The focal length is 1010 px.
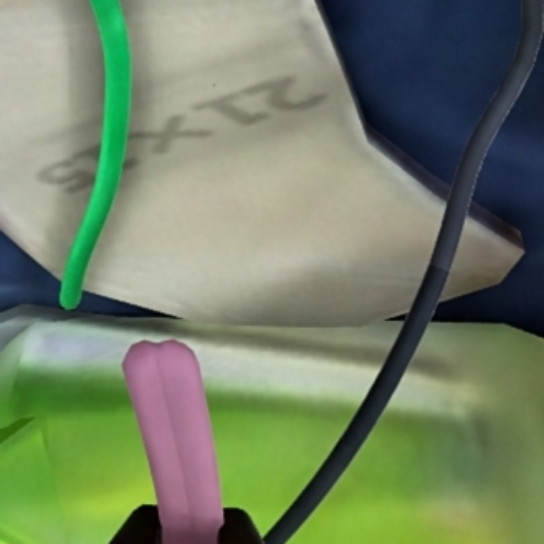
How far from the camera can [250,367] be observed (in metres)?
0.273

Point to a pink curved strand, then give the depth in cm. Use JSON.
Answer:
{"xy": [187, 440], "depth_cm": 9.1}

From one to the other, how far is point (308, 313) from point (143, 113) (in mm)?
83

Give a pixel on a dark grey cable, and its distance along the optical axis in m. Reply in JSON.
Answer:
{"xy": [357, 425], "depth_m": 0.185}

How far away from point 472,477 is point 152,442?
182 millimetres

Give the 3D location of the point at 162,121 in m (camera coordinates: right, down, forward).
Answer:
(-0.026, -0.035, 0.234)

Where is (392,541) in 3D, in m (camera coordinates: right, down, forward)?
(0.030, 0.068, 0.262)

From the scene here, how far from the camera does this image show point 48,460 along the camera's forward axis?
0.869ft

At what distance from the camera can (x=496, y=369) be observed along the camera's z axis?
0.274 meters

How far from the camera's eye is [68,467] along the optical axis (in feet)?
0.868

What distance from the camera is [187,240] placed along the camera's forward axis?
0.265 metres

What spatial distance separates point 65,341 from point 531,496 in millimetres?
131

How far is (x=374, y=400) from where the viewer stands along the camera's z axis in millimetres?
183

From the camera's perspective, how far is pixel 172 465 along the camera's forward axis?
95mm

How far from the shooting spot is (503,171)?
0.829 feet

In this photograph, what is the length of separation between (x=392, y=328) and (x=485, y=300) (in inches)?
1.10
